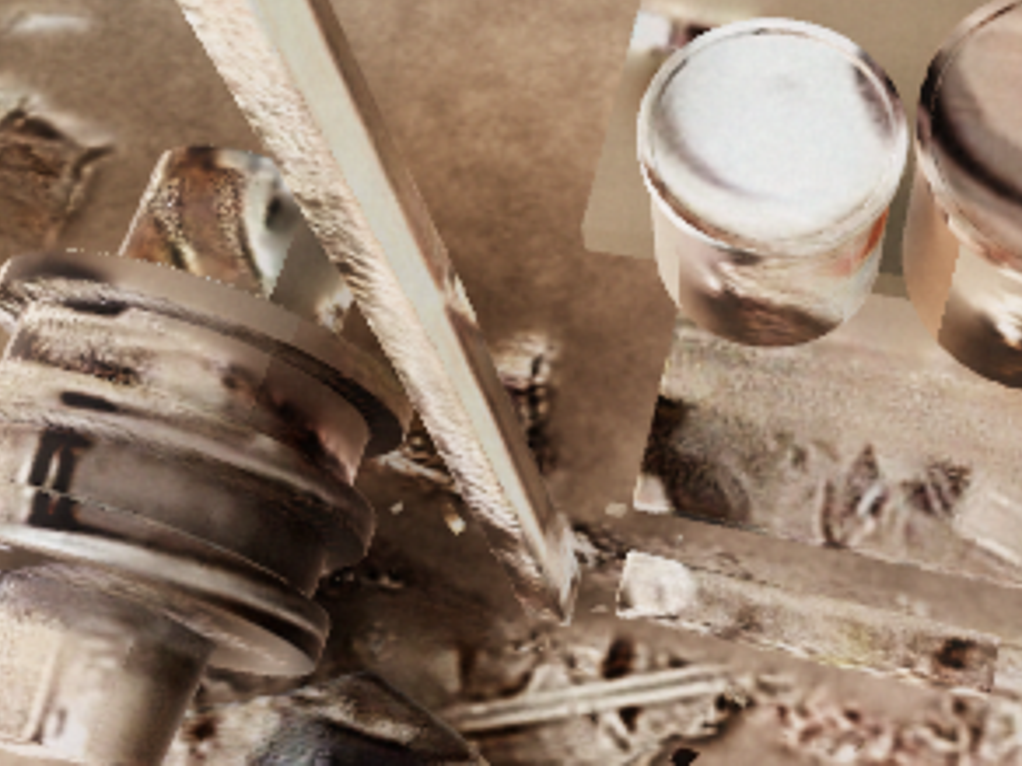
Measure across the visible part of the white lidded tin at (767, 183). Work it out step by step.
Actual span ≈ 8.1 cm
Edges: (651, 203), (906, 160)
Apparent span = √((906 − 651)² + (203 − 160)²) = 259 px
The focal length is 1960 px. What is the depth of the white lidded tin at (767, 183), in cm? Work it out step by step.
Depth = focal length × actual span ÷ apparent span = 1960 × 8.1 ÷ 259 = 61.3 cm
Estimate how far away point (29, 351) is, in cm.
105.6
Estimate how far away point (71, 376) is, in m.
1.005
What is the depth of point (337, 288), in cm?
113.8
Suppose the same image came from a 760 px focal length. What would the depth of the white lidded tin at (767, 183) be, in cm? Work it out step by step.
Depth = focal length × actual span ÷ apparent span = 760 × 8.1 ÷ 259 = 23.8 cm
